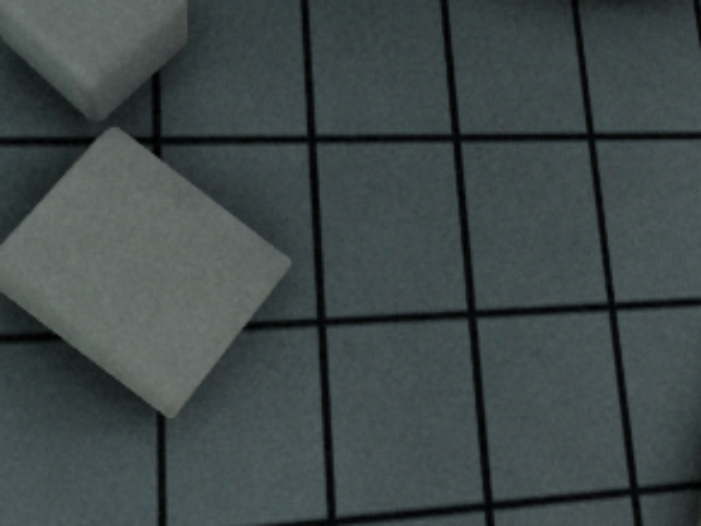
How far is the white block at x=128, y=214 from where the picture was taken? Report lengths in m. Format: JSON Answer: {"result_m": 0.199}
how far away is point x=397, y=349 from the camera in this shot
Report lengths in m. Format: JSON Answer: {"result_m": 0.232}
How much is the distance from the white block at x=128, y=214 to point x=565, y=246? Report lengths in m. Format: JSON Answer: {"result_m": 0.113}
